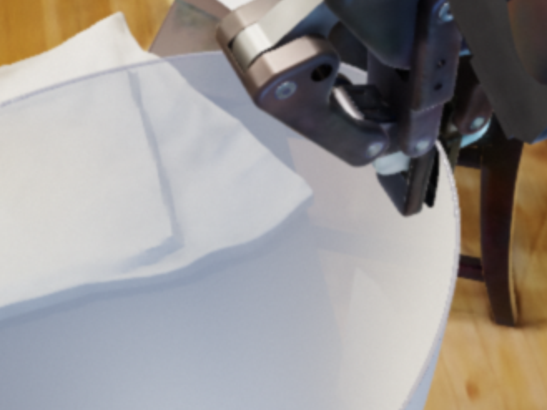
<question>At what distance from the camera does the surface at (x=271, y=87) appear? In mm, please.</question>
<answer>I'd estimate 237 millimeters.</answer>
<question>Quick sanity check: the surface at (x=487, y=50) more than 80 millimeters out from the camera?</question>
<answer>Yes</answer>
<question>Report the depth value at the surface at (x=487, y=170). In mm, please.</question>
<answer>1148 millimeters or so.</answer>
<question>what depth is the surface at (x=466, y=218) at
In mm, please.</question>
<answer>The depth is 1554 millimeters.</answer>
